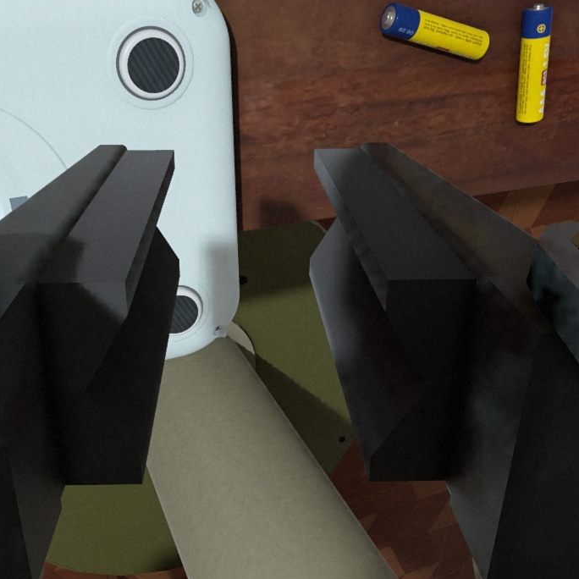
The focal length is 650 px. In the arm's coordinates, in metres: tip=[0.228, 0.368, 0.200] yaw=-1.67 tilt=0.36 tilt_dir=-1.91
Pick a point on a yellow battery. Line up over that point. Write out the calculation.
Yellow battery: at (536, 43)
Going straight down, the gripper lands at: (111, 88)
Offset right in the picture ≈ 0.165 m
Offset up in the picture ≈ 0.002 m
Picture right, in the arm's axes = (cos(yaw), sin(yaw)) = (cos(-1.67), sin(-1.67)) = (-0.099, -0.995)
Picture up, in the arm's axes = (-sin(yaw), cos(yaw)) = (0.995, -0.099)
Move = offset right × picture right + offset up × picture up = 0.165 × (-0.099, -0.995) + 0.002 × (0.995, -0.099) = (-0.014, -0.164) m
Target = tip + move = (0.228, 0.368) + (-0.014, -0.164) = (0.214, 0.204) m
Distance to move = √((-0.014)² + (-0.164)²) = 0.165 m
Lined up already (within 0.02 m)? 0.165 ≥ 0.02, so no
